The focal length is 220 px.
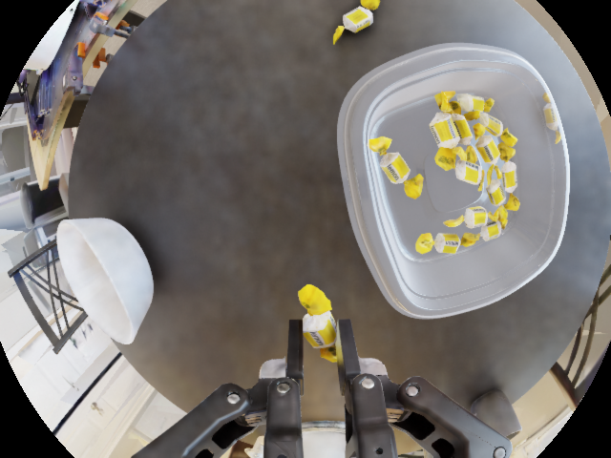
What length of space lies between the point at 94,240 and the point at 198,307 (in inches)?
5.63

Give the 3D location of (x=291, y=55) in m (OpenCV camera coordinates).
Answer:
(-0.011, -0.133, 0.136)

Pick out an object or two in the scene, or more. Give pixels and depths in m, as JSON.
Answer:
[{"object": "white bowl", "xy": [119, 263], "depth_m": 0.158}, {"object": "chair", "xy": [52, 244], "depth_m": 0.567}, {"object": "sweet", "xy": [326, 330], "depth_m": 0.105}]

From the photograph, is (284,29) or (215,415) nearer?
(215,415)

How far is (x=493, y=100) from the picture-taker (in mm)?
110

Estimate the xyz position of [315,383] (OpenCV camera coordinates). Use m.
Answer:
(0.014, 0.210, 0.255)

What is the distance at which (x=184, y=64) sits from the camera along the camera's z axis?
14.5 centimetres

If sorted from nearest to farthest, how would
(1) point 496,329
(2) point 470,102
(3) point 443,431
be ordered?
(3) point 443,431 < (2) point 470,102 < (1) point 496,329

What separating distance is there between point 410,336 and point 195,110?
12.11 inches

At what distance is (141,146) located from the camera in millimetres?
178

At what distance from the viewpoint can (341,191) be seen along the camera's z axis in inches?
6.60

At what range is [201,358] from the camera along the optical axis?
278 mm

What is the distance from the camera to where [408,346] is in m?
0.212

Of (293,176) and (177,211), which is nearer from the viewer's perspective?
(293,176)

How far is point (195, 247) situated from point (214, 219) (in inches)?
1.63

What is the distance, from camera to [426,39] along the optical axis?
0.113m

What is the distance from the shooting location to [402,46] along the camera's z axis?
0.394 ft

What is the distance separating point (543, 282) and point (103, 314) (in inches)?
22.81
